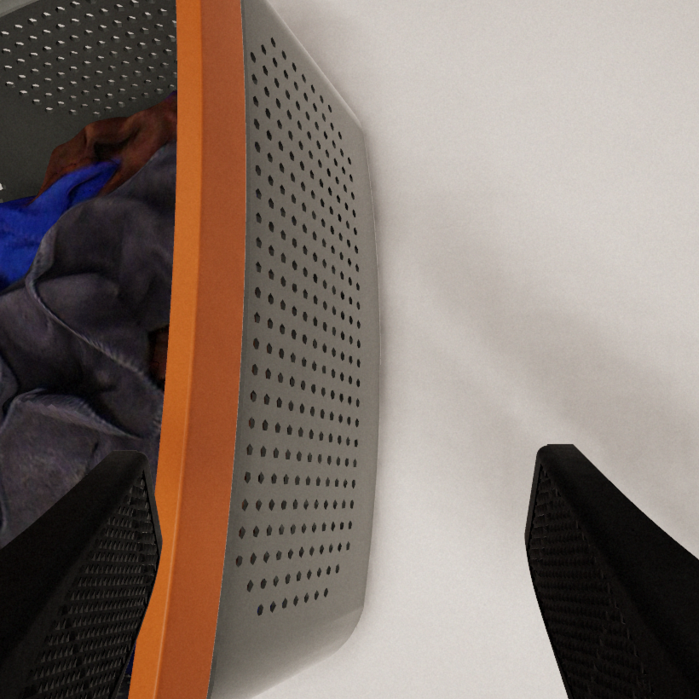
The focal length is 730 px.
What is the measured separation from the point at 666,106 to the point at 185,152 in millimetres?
259

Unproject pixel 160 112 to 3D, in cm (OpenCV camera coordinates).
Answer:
(-10.8, -13.5, 42.3)

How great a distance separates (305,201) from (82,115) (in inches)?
9.11

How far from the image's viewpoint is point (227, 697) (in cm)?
27.1

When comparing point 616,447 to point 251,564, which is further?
point 616,447

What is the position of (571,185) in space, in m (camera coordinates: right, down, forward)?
(0.117, -0.086, 0.385)

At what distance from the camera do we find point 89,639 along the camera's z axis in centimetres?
9.5

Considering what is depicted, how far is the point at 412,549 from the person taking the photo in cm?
38.2

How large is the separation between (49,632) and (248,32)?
27.8 centimetres

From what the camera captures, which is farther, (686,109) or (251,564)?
(686,109)

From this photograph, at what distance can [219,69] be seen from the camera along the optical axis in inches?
10.02

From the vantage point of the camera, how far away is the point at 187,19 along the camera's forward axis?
0.821 ft

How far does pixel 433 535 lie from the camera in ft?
1.24

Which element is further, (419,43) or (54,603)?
(419,43)

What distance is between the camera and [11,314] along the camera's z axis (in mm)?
381

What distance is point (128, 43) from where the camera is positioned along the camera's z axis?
0.42 meters

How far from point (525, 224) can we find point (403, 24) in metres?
0.15
